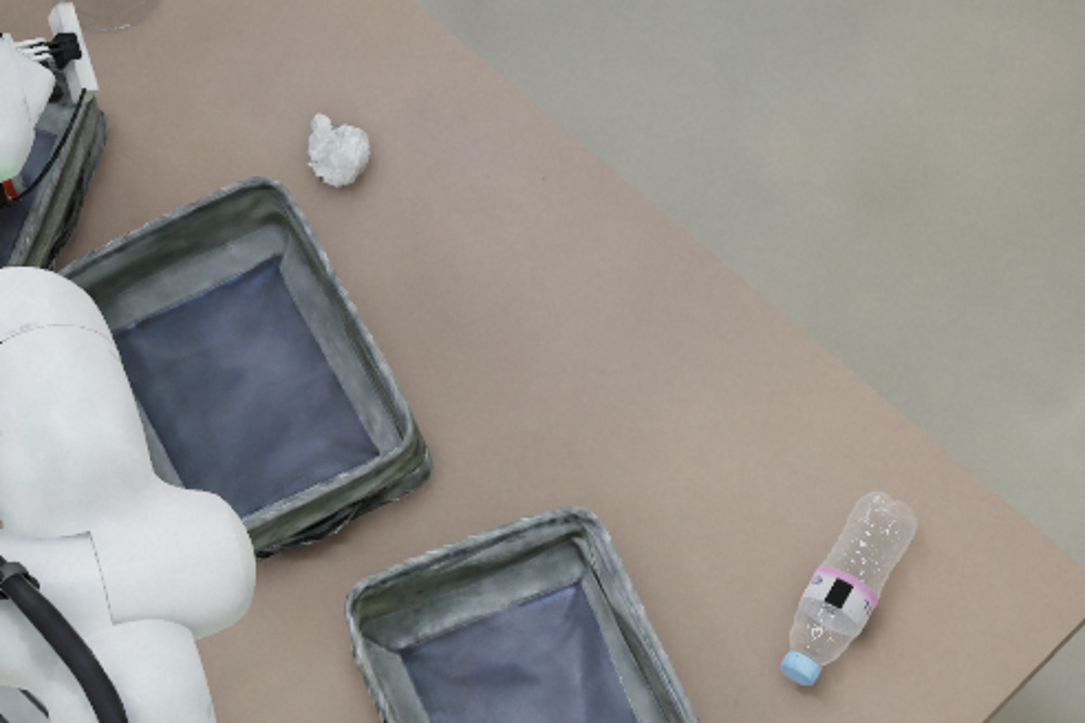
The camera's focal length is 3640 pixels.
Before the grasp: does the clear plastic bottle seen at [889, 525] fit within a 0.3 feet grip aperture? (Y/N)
Y.
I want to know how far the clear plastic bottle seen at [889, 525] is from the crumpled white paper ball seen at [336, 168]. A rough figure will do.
2 feet.
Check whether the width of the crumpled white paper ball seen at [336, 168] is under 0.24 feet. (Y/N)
Y.
